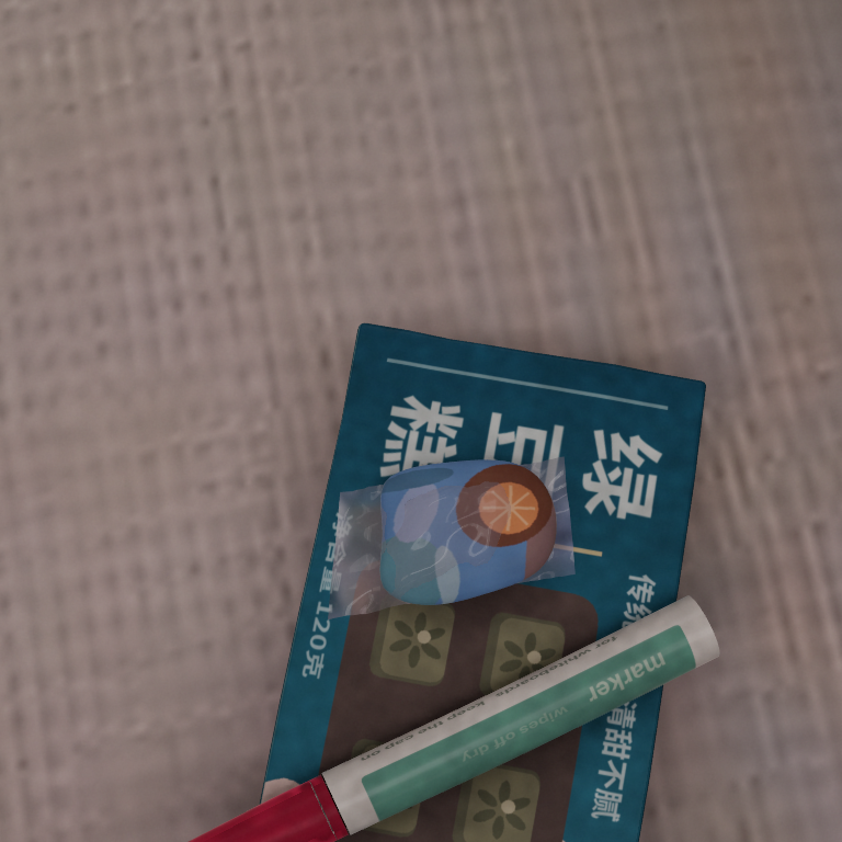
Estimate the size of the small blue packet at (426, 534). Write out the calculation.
Real size ≈ 6.1 cm
Endpoints: (335, 547), (569, 516)
Size in the image = √((569 - 335)² + (547 - 516)²) = 236 px
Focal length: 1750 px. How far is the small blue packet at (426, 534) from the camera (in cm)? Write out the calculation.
Depth = focal length · real size / size in the image = 1750 · 6.1 / 236 = 45.2 cm
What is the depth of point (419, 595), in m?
0.438
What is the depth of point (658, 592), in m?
0.446
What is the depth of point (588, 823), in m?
0.430
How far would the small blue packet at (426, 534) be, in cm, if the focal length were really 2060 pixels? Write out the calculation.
Depth = focal length · real size / size in the image = 2060 · 6.1 / 236 = 53.2 cm
